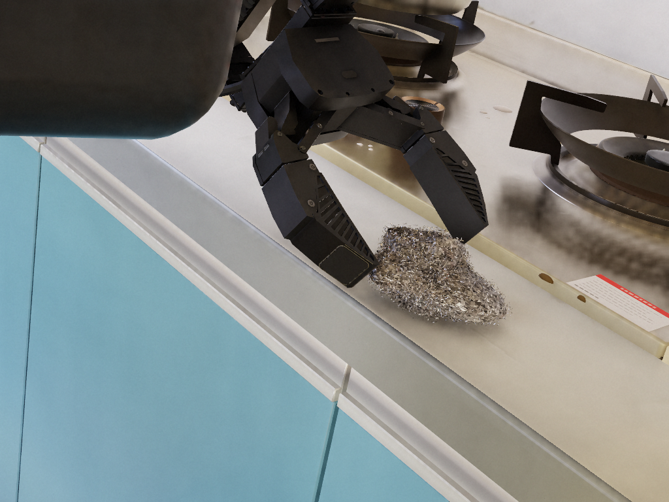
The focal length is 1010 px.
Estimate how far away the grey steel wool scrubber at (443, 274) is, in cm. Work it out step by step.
Real size ≈ 5.1 cm
Endpoints: (430, 317), (455, 237)
Size in the image = √((455 − 430)² + (317 − 237)²) = 84 px
Distance from the camera = focal length × real size ÷ size in the image = 1010 × 5.1 ÷ 84 = 61.3 cm
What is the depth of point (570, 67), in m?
1.24
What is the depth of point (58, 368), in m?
1.05
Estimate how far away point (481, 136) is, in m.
0.95
